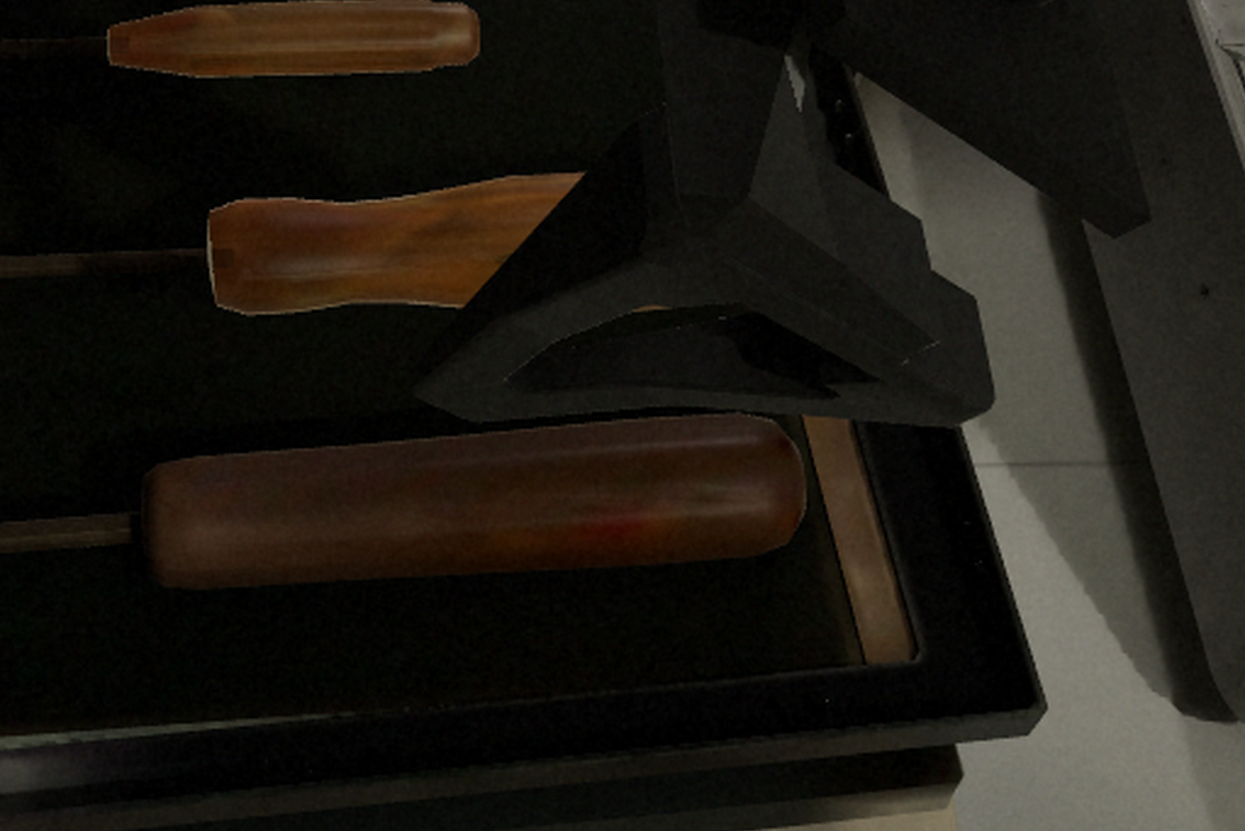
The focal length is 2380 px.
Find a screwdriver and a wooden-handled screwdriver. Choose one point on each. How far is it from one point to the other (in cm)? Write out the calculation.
Screwdriver: at (615, 498), depth ~ 42.7 cm
Wooden-handled screwdriver: at (422, 30), depth ~ 49.9 cm
Difference across the image ~ 9.3 cm
Depth difference = 49.9 - 42.7 = 7.2 cm
Total distance = sqrt(difference across the image**2 + depth difference**2) = sqrt(9.3**2 + 7.2**2) = 11.8 cm
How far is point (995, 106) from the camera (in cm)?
29.4
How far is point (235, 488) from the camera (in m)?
0.421
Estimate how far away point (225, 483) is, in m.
0.421
